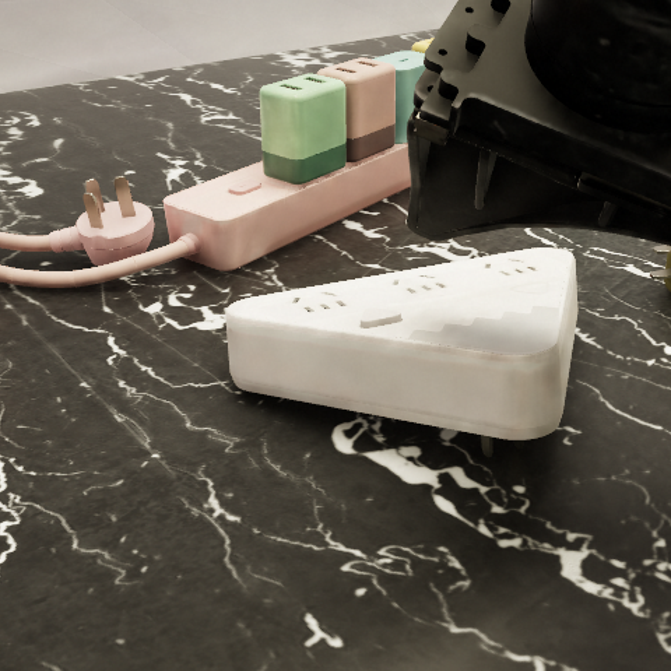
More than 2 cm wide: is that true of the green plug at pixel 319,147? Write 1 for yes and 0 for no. 1
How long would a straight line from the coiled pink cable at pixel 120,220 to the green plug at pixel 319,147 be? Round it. Estimated: 10 cm.
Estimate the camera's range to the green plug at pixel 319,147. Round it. The camera is 53 cm from the green plug at pixel 319,147.
